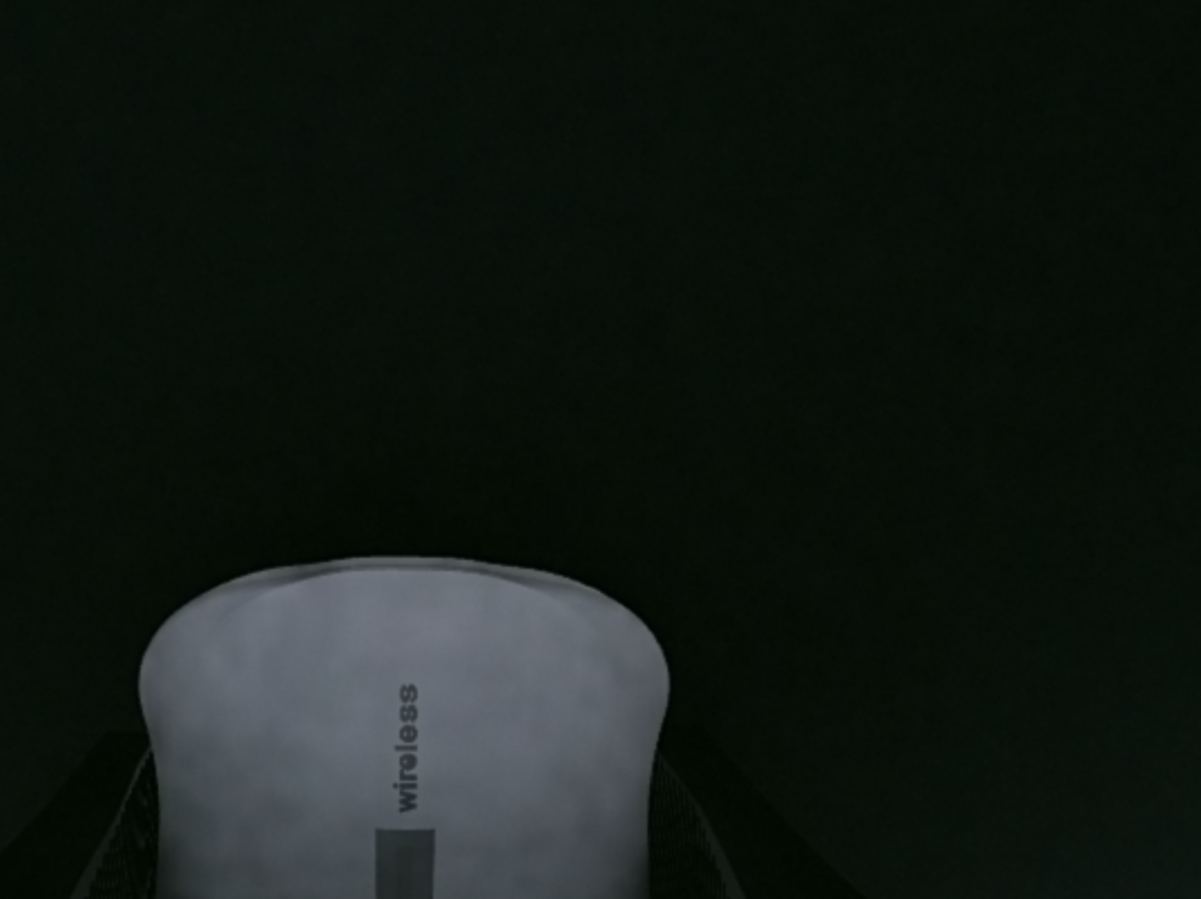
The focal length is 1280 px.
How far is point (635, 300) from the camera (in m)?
0.14
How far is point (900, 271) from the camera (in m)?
0.14
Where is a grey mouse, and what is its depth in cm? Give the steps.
Position in the image: (434, 772)
Endpoints: (158, 808), (647, 808)
Apparent size = 647 − 158 = 489 px
Real size ≈ 5.0 cm
Depth = focal length × real size / apparent size = 1280 × 5.0 / 489 = 13.1 cm
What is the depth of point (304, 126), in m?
0.12
